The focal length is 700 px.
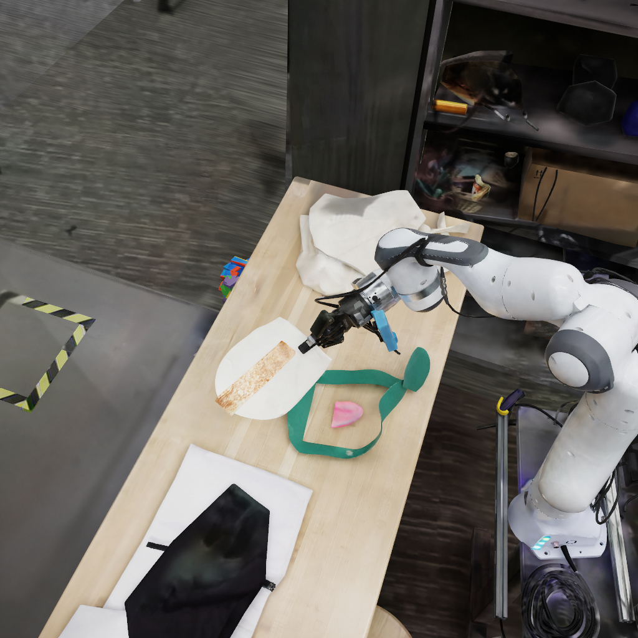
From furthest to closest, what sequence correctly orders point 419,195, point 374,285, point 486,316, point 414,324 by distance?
point 419,195 → point 414,324 → point 374,285 → point 486,316

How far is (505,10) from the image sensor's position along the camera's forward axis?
1878 millimetres

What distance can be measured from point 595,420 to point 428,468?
1.564 metres

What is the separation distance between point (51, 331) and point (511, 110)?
207.9cm

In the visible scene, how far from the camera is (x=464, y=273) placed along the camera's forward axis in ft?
4.084

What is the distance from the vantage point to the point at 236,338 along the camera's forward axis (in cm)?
179.3

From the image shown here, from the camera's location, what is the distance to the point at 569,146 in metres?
2.109

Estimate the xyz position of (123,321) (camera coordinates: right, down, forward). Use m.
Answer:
(-0.863, 0.010, 3.087)

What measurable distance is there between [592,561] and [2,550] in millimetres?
1950

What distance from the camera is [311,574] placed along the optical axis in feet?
4.721

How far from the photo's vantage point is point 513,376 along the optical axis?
2996 millimetres

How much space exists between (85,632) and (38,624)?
1.151 metres

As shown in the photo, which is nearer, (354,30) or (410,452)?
(410,452)

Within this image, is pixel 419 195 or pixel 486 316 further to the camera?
pixel 419 195

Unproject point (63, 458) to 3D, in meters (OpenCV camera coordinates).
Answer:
(-0.974, 0.534, 2.668)

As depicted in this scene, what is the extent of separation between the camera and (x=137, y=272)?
326.5 cm

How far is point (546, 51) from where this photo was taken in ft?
7.721
